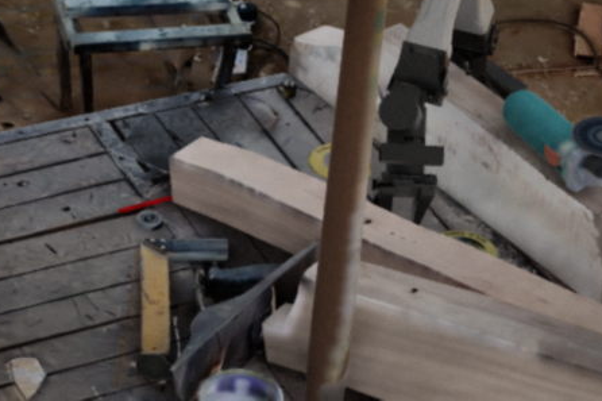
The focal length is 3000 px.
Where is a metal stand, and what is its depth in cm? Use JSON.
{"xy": [222, 12], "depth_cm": 564.5}
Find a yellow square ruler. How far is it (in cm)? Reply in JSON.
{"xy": [192, 249], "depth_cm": 430.8}
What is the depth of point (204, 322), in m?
4.08
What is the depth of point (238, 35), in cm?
554.9
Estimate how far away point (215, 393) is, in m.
3.91
